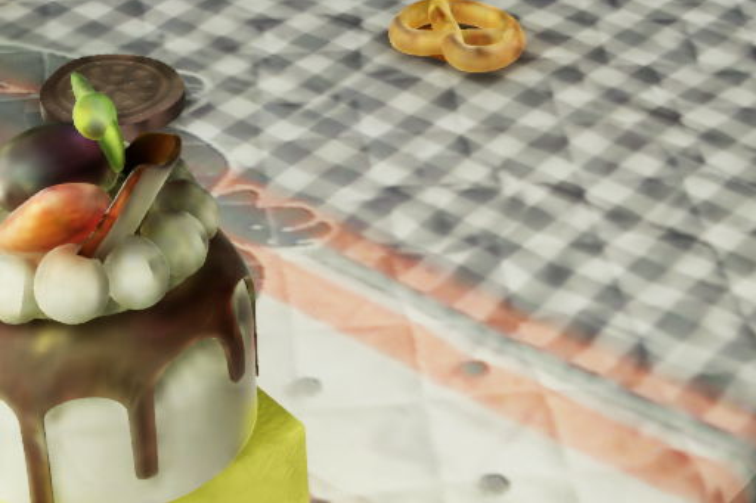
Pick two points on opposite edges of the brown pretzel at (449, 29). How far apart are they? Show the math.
Actual size: about 4.7 cm
Endpoints: (397, 13), (521, 51)
Apparent size = sqrt((521 - 397)^2 + (51 - 13)^2) = 130 px
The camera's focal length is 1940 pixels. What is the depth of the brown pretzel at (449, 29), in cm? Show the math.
Distance = focal length * actual size / apparent size = 1940 * 4.7 / 130 = 70.1 cm
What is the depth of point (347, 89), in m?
0.653
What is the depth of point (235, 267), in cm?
40.3
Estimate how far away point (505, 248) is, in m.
0.585
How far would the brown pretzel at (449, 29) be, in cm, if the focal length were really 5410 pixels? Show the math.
Distance = focal length * actual size / apparent size = 5410 * 4.7 / 130 = 195.6 cm
